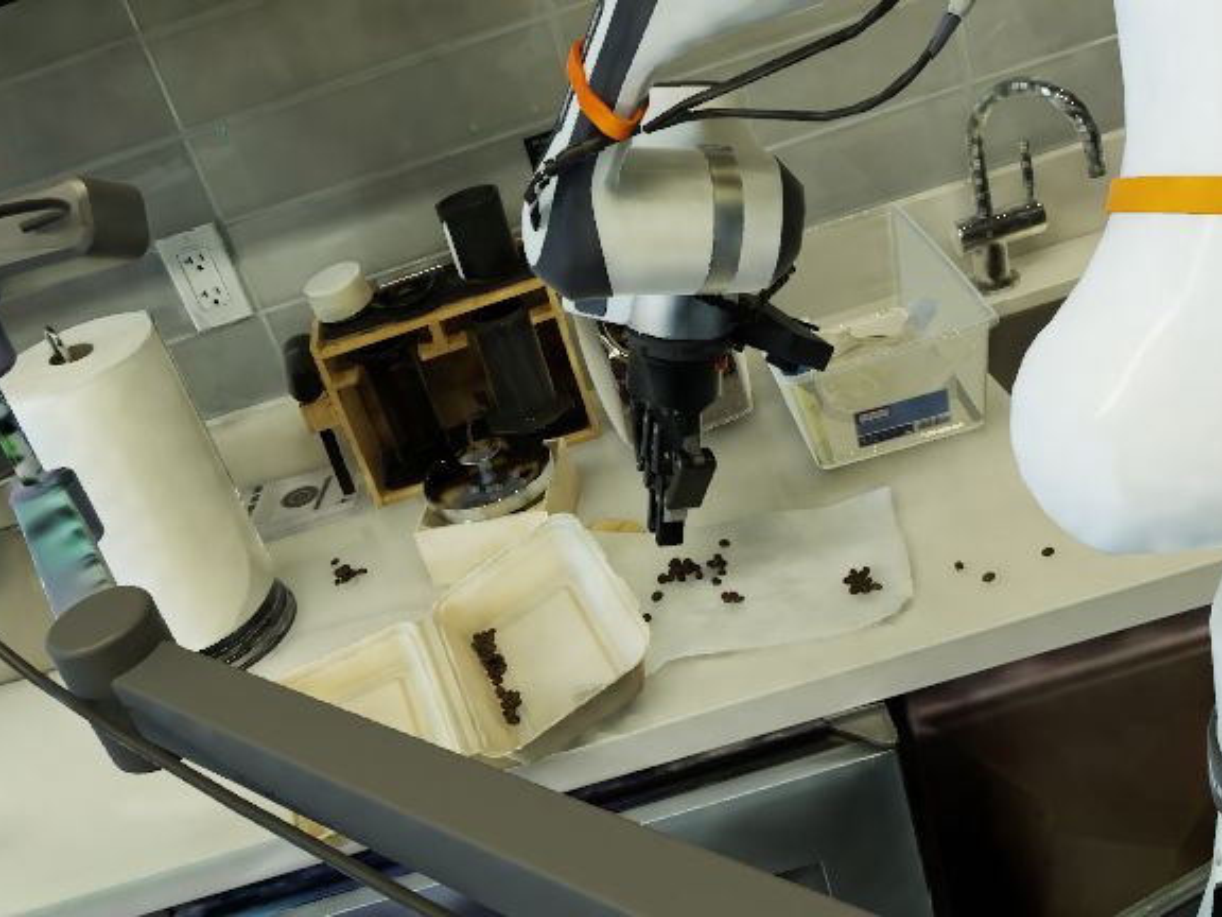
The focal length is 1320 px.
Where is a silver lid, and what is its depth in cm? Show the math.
Pixel: (484, 472)
Edge pixels: (426, 499), (551, 457)
Span in the image = √((551 - 426)² + (499 - 457)²) = 132 px
Physical span ≈ 12.4 cm
Distance = focal length · physical span / span in the image = 1320 · 12.4 / 132 = 124.0 cm
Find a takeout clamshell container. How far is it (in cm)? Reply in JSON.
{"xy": [584, 614], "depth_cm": 110.6}
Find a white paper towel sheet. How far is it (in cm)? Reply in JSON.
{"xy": [781, 595], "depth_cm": 108.4}
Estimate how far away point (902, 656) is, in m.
0.986
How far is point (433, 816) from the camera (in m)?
0.295
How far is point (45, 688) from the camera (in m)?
0.394
